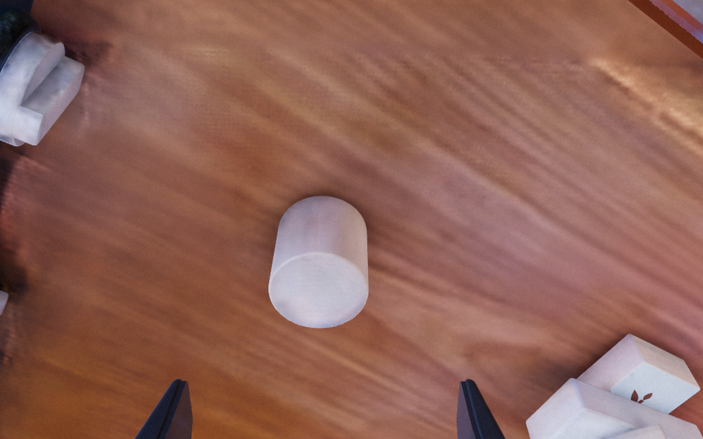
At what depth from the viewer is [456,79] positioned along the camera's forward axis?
0.589 feet

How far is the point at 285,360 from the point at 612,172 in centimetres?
13.6

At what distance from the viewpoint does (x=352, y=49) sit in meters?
0.174

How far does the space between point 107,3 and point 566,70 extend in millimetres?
127

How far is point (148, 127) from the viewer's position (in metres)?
0.187

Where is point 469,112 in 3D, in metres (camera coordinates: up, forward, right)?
(0.031, 0.185, 0.035)

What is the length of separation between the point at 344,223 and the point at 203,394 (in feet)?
0.364

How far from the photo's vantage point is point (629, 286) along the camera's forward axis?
0.735ft

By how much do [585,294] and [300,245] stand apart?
0.110 m

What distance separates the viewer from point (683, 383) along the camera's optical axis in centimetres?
23.1

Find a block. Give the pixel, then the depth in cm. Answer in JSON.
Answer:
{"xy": [653, 382], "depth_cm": 23.1}

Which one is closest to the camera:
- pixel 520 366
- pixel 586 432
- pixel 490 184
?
pixel 490 184

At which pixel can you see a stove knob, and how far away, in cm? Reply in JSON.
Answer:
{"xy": [42, 84], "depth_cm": 15.8}

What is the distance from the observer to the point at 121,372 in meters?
0.247

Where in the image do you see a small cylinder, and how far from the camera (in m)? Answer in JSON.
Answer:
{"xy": [302, 278], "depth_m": 0.181}

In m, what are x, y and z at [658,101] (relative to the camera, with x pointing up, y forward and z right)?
(0.034, 0.184, 0.090)

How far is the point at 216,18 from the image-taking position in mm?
169

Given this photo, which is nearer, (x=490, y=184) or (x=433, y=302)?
(x=490, y=184)

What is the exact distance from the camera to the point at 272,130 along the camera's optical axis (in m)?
0.188

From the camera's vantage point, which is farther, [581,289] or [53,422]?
[53,422]
